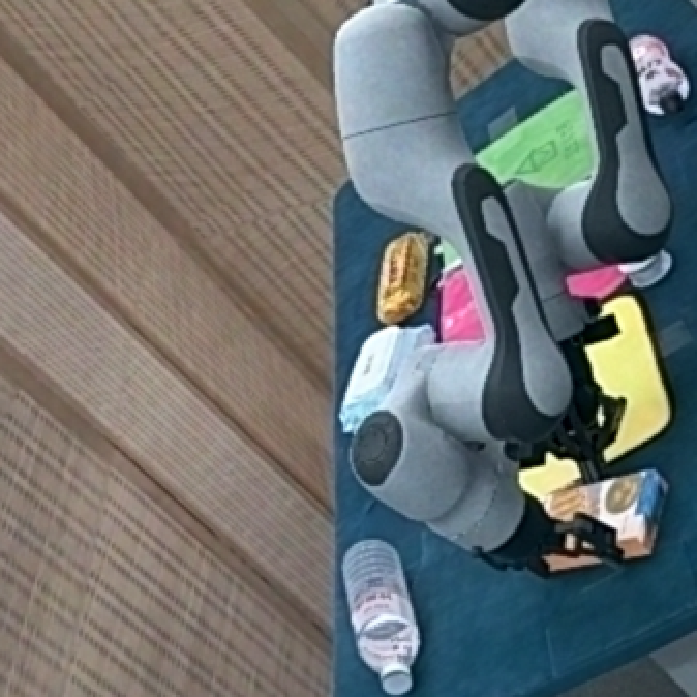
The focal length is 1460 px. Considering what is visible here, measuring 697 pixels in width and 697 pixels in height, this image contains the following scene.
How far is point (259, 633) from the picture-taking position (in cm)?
245.2

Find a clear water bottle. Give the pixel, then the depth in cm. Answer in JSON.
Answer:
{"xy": [385, 592], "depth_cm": 169.2}

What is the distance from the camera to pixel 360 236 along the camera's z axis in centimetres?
254.2

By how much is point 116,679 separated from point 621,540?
975mm

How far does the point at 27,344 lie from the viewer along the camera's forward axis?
2313mm

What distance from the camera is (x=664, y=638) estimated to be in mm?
1473

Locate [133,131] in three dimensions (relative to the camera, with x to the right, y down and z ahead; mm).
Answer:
(-454, -457, 3111)

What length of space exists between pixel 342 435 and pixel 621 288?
457 millimetres

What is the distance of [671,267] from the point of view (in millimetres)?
1881

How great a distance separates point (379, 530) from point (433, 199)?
2.127 ft

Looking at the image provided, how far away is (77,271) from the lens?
9.176 feet

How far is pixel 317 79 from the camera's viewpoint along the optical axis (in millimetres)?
3041

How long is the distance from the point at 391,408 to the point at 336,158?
1817mm

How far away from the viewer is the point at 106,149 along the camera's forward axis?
3.140 meters

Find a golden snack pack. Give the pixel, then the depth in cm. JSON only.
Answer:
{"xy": [402, 269], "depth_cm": 225.3}

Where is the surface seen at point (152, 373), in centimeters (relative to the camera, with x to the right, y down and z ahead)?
(-37.2, 4.6, 276.0)
